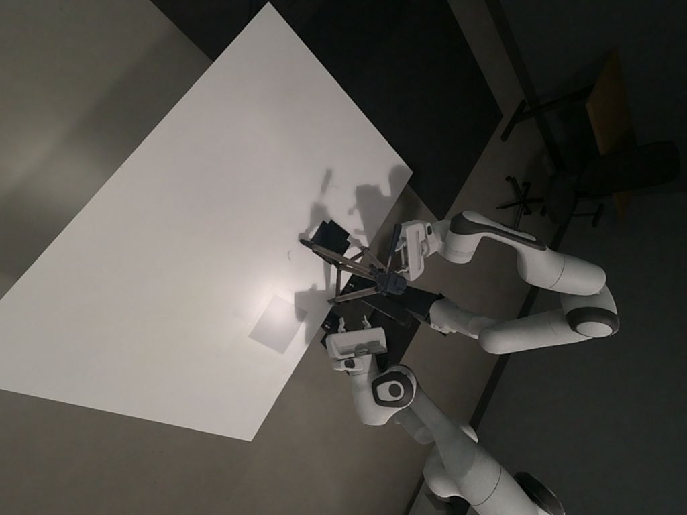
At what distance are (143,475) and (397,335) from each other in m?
1.70

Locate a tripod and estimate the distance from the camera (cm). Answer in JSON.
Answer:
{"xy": [384, 281], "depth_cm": 55.8}

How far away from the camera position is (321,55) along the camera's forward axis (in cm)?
154.6

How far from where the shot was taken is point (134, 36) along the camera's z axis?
1126mm

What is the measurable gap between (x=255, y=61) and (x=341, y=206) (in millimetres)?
536

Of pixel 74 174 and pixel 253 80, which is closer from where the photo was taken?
pixel 253 80

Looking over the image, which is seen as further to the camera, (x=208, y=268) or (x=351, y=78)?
(x=351, y=78)

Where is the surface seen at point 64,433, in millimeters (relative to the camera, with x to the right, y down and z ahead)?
(-1406, 888, 1151)

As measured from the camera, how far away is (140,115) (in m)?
1.16

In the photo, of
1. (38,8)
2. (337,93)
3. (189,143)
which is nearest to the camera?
(189,143)

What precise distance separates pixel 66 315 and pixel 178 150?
1.713ft

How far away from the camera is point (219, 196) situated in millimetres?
718

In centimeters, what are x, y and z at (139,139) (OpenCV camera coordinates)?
(-104.8, -60.7, 117.1)

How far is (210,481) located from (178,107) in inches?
83.02

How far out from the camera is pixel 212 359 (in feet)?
2.48

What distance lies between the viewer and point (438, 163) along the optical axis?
2137 millimetres

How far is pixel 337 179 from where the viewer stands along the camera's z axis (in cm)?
89.5

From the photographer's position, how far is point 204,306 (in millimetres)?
729
